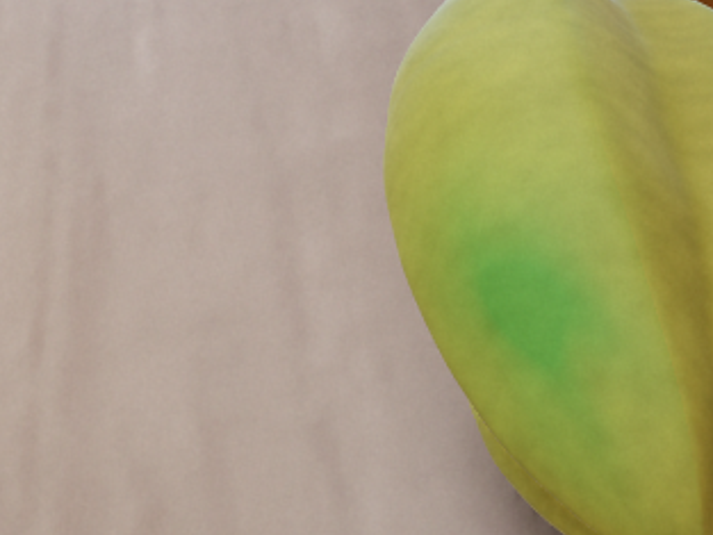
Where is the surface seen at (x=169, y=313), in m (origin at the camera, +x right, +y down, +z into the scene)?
(-0.035, 0.008, 0.259)

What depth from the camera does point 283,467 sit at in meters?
0.23

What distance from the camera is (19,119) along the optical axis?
319 mm

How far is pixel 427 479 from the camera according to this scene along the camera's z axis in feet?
0.71

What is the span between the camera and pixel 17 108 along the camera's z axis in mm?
322

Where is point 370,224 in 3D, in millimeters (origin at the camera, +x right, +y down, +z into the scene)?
(2, -8, 256)

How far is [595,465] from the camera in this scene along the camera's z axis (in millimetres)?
164

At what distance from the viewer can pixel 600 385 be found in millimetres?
163

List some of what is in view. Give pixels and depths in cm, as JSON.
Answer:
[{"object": "yellow green starfruit", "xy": [595, 196], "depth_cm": 16.7}]

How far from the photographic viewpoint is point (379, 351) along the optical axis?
0.24 m

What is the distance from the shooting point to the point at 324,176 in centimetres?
26.9
